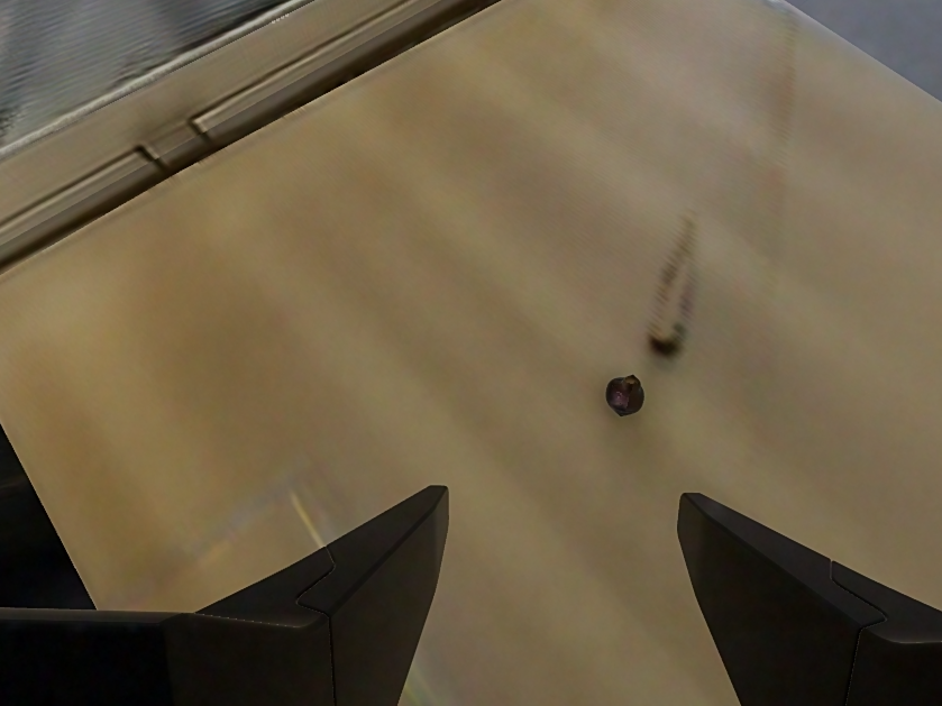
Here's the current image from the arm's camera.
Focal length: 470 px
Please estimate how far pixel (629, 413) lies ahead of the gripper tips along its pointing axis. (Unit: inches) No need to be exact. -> roughly 5 in
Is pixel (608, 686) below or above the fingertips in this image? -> below
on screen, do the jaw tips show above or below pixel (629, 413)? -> below
